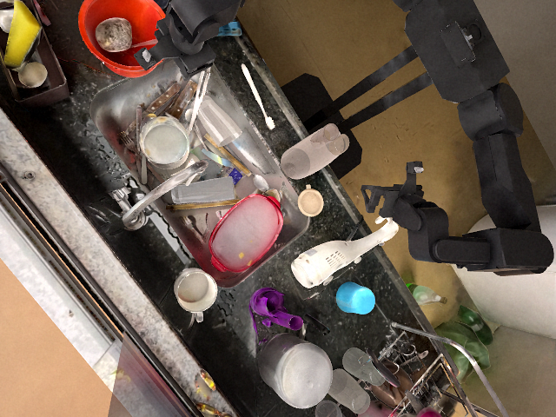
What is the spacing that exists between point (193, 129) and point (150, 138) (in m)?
0.128

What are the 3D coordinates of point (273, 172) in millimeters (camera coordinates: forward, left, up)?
(1023, 14, 106)

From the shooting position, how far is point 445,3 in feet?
2.642

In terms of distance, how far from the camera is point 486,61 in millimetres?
839

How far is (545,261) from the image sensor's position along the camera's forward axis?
0.760m

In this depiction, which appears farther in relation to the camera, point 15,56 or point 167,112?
point 167,112

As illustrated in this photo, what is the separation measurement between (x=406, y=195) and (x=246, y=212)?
0.409 m

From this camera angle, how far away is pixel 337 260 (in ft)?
2.917

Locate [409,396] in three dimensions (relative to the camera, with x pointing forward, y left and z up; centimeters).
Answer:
(77.3, -29.2, -41.7)

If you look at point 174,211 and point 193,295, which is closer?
point 193,295

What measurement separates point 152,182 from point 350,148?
53.21 inches

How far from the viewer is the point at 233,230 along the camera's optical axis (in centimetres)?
92.7

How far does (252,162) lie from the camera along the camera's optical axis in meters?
1.045

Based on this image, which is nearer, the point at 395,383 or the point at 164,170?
the point at 395,383

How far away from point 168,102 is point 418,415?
0.997m

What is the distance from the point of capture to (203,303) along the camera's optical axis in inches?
31.10

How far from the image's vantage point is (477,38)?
834 millimetres
